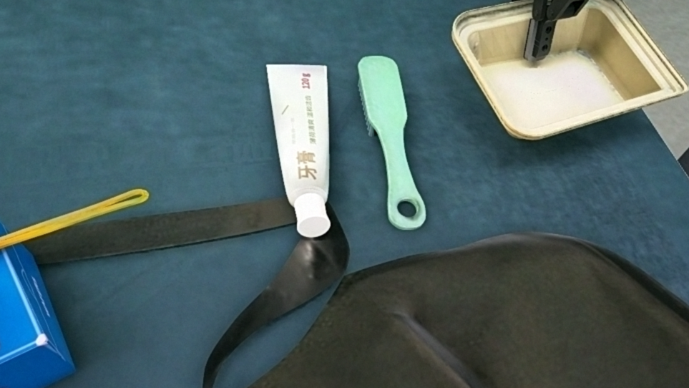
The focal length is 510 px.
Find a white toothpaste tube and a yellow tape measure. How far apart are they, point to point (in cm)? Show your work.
White toothpaste tube: at (291, 94), depth: about 42.6 cm
Yellow tape measure: at (38, 230), depth: about 27.9 cm
Gap in the image plane: about 15.1 cm
Depth gap = 42.6 - 27.9 = 14.7 cm
Distance = sqrt(gap in the image plane^2 + depth gap^2) = sqrt(15.1^2 + 14.7^2) = 21.1 cm
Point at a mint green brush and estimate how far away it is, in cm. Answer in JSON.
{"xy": [378, 104], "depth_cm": 42.4}
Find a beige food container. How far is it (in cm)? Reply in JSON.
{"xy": [621, 51], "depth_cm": 46.9}
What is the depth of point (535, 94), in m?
0.460
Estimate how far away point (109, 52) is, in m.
0.430
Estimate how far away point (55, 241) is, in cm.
33.0
